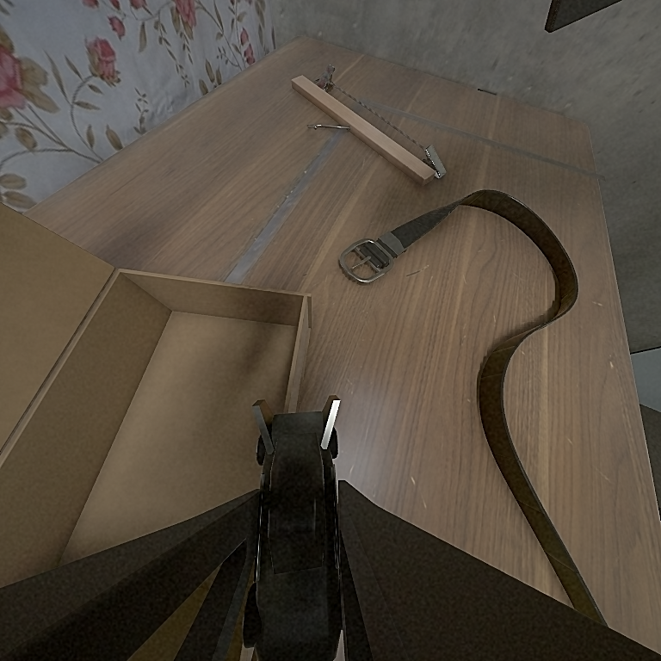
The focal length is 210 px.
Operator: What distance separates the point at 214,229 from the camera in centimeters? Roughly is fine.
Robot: 26 cm
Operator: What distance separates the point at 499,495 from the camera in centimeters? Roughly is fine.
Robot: 18 cm
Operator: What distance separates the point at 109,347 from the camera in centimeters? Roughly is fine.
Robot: 15 cm
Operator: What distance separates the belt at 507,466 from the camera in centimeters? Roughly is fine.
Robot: 17 cm
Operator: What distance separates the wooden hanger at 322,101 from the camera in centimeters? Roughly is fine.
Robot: 38 cm
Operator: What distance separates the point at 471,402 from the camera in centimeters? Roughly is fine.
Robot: 20 cm
